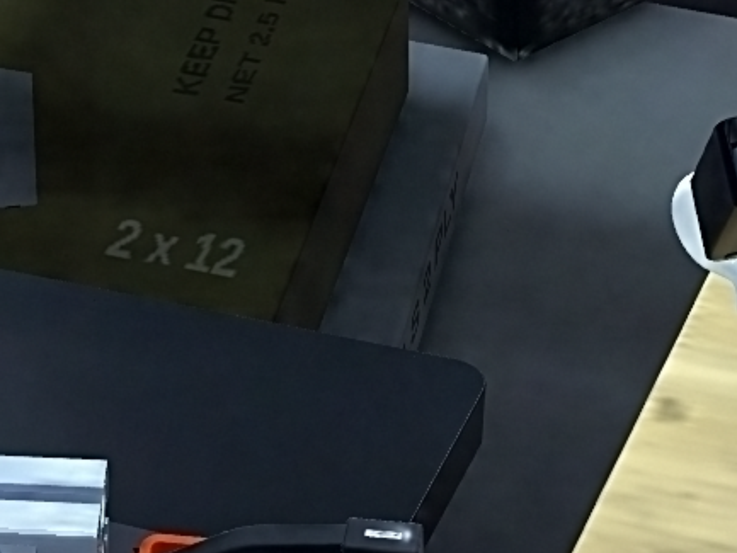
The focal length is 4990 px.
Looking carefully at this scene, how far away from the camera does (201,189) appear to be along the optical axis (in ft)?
9.28

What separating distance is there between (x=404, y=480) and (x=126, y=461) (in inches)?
4.06

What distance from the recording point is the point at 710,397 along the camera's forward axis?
1.75m

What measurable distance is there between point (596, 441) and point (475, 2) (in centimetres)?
42.8

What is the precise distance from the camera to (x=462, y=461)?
188.1 cm

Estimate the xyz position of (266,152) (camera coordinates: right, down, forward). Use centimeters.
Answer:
(-5.9, -7.1, 285.9)

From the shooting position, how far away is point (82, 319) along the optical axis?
1.92 meters

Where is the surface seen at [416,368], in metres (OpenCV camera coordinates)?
(0.018, 0.035, 1.902)

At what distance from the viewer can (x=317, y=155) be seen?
9.371 ft

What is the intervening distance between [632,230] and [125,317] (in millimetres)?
1141

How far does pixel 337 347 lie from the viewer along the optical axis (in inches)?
75.25

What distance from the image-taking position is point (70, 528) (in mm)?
1721

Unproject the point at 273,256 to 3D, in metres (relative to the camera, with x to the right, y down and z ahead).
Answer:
(-0.053, -0.011, 2.776)

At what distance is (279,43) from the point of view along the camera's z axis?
2953 millimetres

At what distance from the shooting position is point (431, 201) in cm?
297.3
